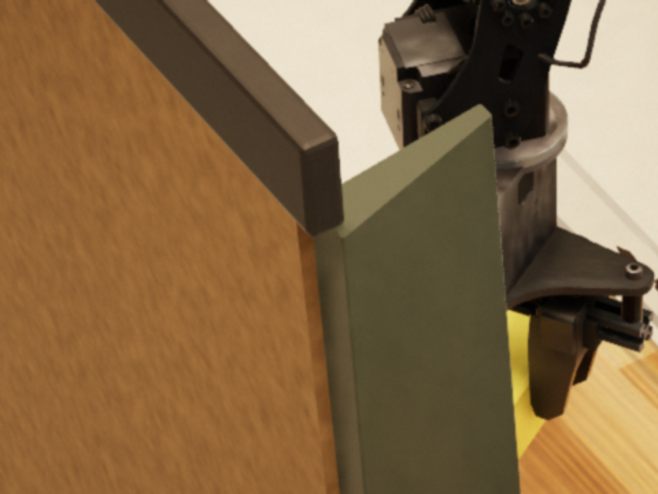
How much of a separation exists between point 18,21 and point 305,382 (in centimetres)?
14.2

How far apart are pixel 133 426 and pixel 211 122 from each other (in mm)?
175

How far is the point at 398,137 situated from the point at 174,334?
195 millimetres

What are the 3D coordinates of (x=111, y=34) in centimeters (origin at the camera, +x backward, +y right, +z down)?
(-76.9, -5.0, -4.9)

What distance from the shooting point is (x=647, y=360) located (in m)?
1.170

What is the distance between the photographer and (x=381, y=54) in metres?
0.991

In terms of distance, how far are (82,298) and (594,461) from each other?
309 millimetres

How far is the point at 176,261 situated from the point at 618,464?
0.374 meters

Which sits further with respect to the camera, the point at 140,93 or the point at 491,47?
the point at 491,47

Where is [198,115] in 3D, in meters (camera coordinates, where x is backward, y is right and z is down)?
(-0.737, -0.029, -0.029)

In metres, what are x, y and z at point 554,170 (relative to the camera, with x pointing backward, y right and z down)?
(-1.021, 0.069, -0.023)

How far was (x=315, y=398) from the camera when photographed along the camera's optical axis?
740 millimetres

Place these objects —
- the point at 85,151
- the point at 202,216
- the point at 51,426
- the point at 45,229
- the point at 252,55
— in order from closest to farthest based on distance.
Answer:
the point at 252,55
the point at 202,216
the point at 85,151
the point at 45,229
the point at 51,426

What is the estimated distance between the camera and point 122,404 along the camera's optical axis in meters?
0.879

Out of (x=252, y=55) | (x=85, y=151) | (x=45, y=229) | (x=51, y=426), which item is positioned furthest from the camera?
(x=51, y=426)

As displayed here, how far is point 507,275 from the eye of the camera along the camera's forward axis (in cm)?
101.1

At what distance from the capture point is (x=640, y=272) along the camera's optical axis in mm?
1017

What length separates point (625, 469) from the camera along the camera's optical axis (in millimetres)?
1131

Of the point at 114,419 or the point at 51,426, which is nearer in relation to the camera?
the point at 114,419

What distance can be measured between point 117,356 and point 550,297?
21.0 centimetres

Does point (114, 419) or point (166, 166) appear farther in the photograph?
point (114, 419)

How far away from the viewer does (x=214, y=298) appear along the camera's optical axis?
777 millimetres

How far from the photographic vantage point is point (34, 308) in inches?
36.18
